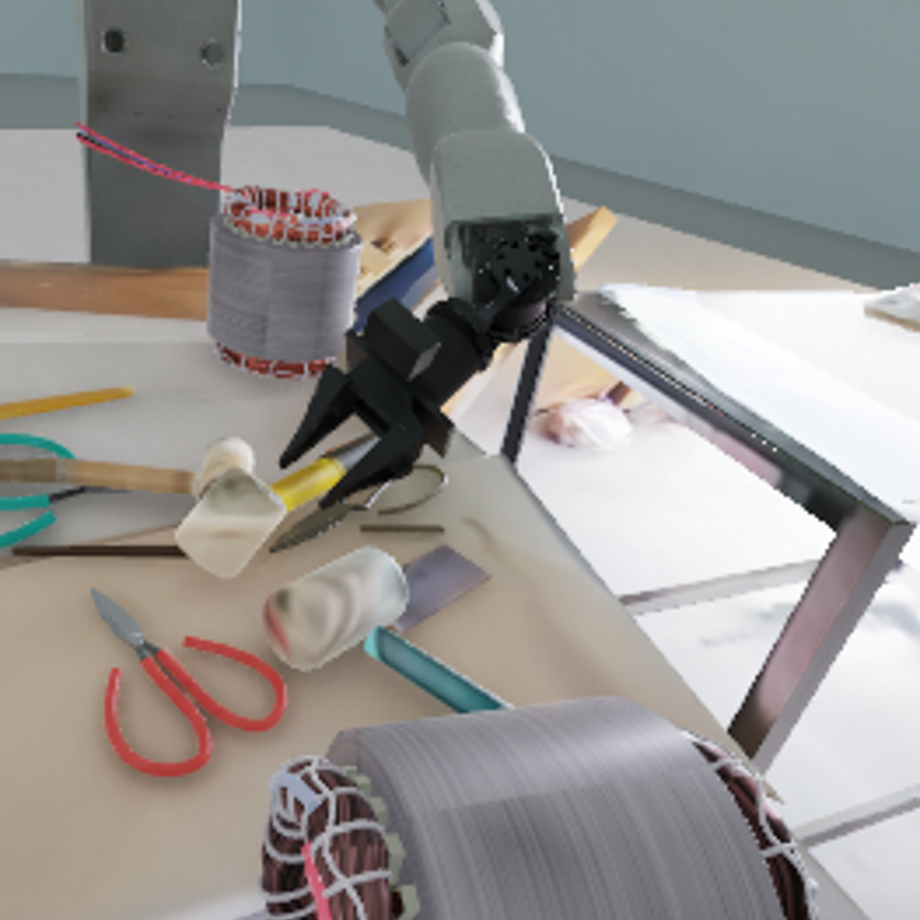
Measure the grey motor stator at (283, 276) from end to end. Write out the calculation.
Physical size ≈ 18.8 cm
Opposite edges: (277, 377), (289, 192)
Size in pixels = √((289 − 277)² + (377 − 192)²) = 185 px
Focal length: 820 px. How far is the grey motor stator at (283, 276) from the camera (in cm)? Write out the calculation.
Distance from the camera = focal length × physical size / size in pixels = 820 × 18.8 / 185 = 83.3 cm
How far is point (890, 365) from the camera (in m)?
1.165
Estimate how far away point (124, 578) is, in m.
0.522
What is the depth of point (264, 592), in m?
0.531
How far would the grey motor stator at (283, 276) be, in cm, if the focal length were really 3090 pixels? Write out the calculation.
Distance from the camera = focal length × physical size / size in pixels = 3090 × 18.8 / 185 = 314.0 cm
